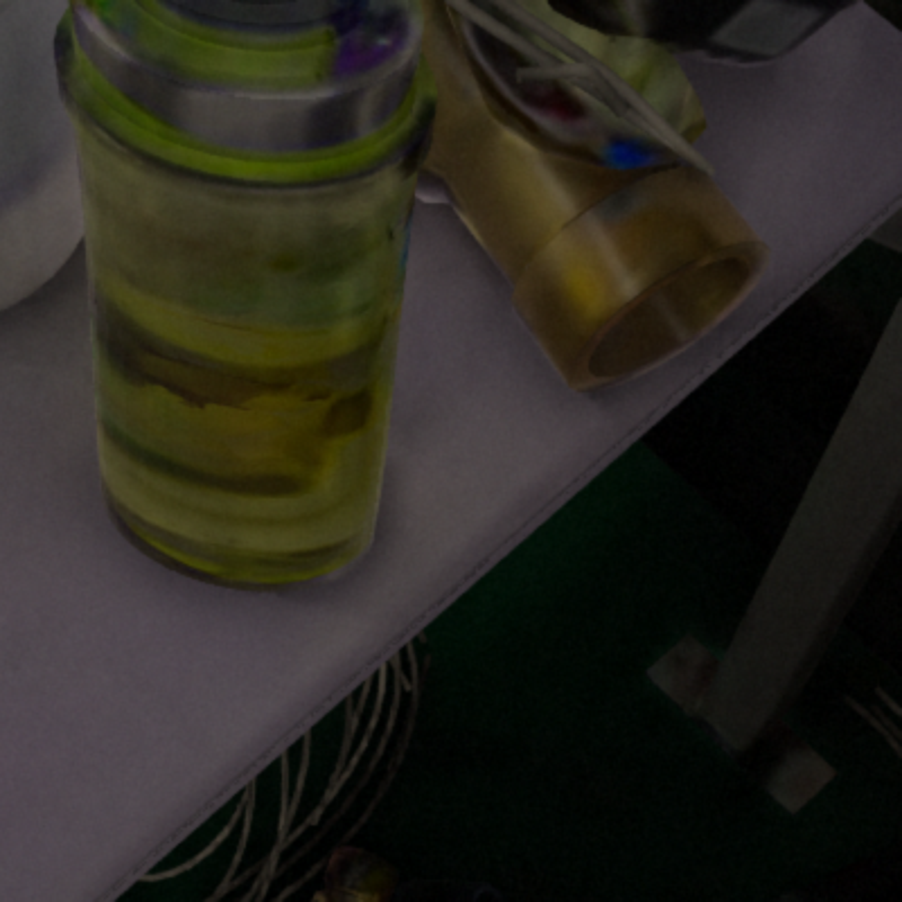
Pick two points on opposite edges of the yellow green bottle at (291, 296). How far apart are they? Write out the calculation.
Actual span ≈ 7.4 cm
Endpoints: (88, 296), (403, 296)
Span in pixels = 403 − 88 = 315 px
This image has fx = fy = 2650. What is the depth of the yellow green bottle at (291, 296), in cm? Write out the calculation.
Depth = focal length × actual span ÷ span in pixels = 2650 × 7.4 ÷ 315 = 62.3 cm
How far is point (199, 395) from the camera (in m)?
0.612
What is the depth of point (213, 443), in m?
0.631
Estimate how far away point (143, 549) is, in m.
0.703
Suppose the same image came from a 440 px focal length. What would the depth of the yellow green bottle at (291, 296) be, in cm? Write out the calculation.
Depth = focal length × actual span ÷ span in pixels = 440 × 7.4 ÷ 315 = 10.3 cm
